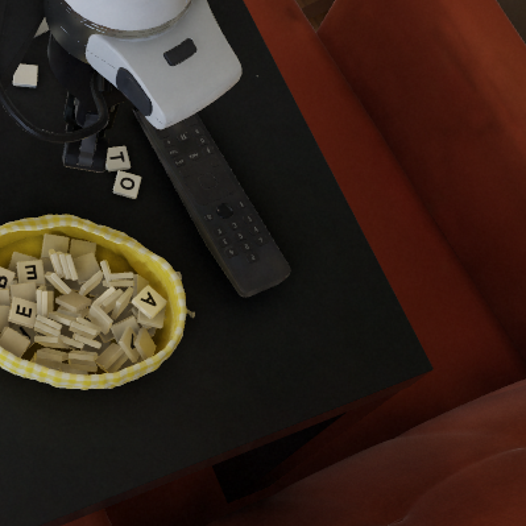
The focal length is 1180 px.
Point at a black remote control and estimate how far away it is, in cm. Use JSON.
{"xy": [208, 174], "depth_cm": 90.0}
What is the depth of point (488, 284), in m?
1.419
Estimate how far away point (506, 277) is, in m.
1.382
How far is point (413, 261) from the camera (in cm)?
143.3
